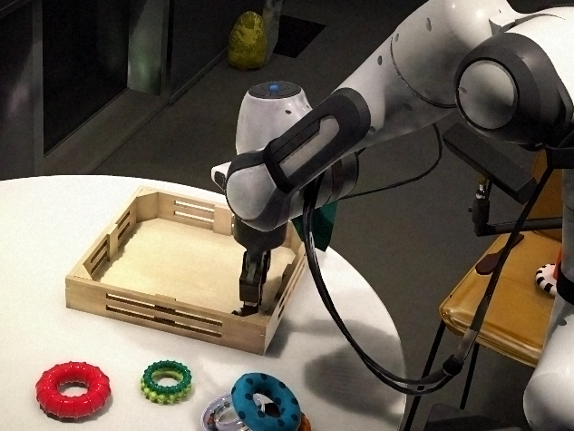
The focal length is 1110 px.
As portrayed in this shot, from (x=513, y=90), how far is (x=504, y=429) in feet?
2.49

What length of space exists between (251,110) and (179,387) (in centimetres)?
37.2

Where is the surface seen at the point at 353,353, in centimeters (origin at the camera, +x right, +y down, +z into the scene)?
(9.4, 19.5, 157.0)

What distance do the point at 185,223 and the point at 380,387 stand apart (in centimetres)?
47.2

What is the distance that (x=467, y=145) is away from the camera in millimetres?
1534

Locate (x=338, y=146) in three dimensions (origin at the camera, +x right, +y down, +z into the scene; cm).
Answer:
(5.7, -7.6, 123.0)

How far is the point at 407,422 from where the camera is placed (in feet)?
7.80

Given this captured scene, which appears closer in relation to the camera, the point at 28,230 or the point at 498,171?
the point at 498,171

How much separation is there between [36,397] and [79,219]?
17.65 inches

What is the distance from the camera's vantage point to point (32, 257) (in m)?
1.70

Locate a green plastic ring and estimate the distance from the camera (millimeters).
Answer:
[147, 371], 1464 millimeters

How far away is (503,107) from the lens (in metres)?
1.03

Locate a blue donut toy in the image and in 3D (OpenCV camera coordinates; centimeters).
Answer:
(255, 383), at (-4.0, 21.1, 139.1)

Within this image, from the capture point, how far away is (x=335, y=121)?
4.016ft

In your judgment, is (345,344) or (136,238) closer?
(345,344)

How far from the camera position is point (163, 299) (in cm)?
154.8

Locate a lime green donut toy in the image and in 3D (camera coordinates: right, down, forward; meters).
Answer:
[176, 396], at (-0.145, 0.237, 1.448)

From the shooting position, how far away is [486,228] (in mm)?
1568

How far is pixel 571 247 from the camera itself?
43.00 inches

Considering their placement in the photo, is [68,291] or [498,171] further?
[68,291]

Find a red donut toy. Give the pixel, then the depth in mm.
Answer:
(80, 408), 1397 mm
